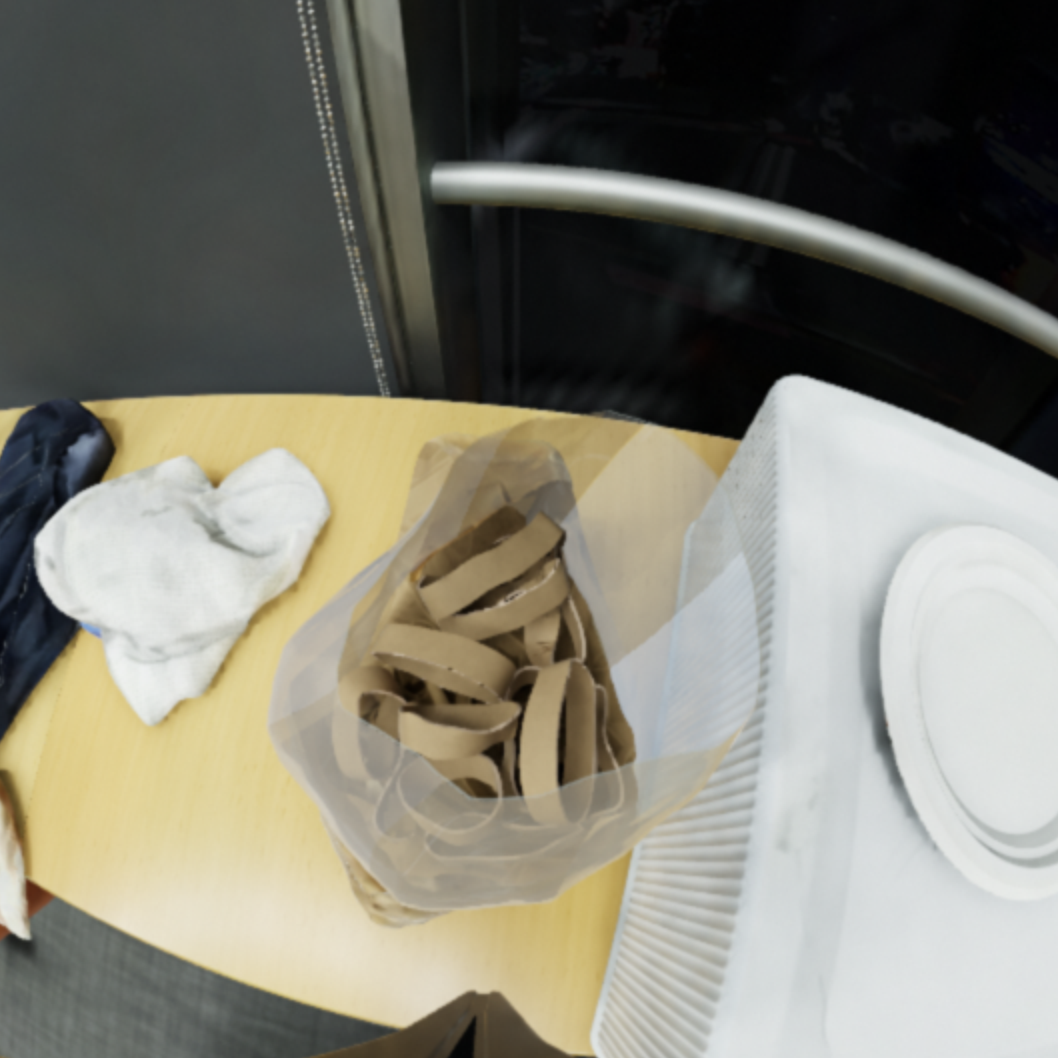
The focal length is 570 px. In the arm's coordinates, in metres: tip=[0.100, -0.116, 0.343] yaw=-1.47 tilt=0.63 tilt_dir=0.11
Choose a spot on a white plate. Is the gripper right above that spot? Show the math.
White plate: pixel (977, 637)
Where the gripper would land: (506, 899)
Offset right in the picture: about 0.212 m
Offset up in the picture: about 0.097 m
Picture right, in the arm's axes = (cos(yaw), sin(yaw)) = (cos(-1.47), sin(-1.47)) = (0.101, -0.995)
Picture up, in the arm's axes = (-sin(yaw), cos(yaw)) = (0.995, 0.101)
Move = offset right * picture right + offset up * picture up = 0.212 * (0.101, -0.995) + 0.097 * (0.995, 0.101) = (0.118, -0.201) m
Target = tip + move = (0.100, -0.116) + (0.118, -0.201) = (0.218, -0.317) m
Distance to move = sqrt(0.118^2 + (-0.201)^2) = 0.233 m
Lined up (within 0.02 m)? 0.233 >= 0.02, so no
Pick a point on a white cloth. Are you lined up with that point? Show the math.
White cloth: pixel (205, 557)
Where the gripper would land: (506, 899)
Offset right in the picture: about -0.203 m
Offset up in the picture: about 0.202 m
Picture right, in the arm's axes = (cos(yaw), sin(yaw)) = (cos(-1.47), sin(-1.47)) = (0.101, -0.995)
Picture up, in the arm's axes = (-sin(yaw), cos(yaw)) = (0.995, 0.101)
Move = offset right * picture right + offset up * picture up = -0.203 * (0.101, -0.995) + 0.202 * (0.995, 0.101) = (0.180, 0.222) m
Target = tip + move = (0.100, -0.116) + (0.180, 0.222) = (0.280, 0.106) m
Distance to move = sqrt(0.180^2 + 0.222^2) = 0.286 m
Lined up (within 0.02 m)? 0.286 >= 0.02, so no
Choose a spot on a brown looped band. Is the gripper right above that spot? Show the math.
Brown looped band: pixel (539, 751)
Where the gripper would land: (506, 899)
Offset right in the picture: about 0.012 m
Offset up in the picture: about 0.058 m
Picture right, in the arm's axes = (cos(yaw), sin(yaw)) = (cos(-1.47), sin(-1.47)) = (0.101, -0.995)
Picture up, in the arm's axes = (-sin(yaw), cos(yaw)) = (0.995, 0.101)
Move = offset right * picture right + offset up * picture up = 0.012 * (0.101, -0.995) + 0.058 * (0.995, 0.101) = (0.059, -0.006) m
Target = tip + move = (0.100, -0.116) + (0.059, -0.006) = (0.159, -0.122) m
Distance to move = sqrt(0.059^2 + (-0.006)^2) = 0.059 m
Lined up (within 0.02 m)? 0.059 >= 0.02, so no
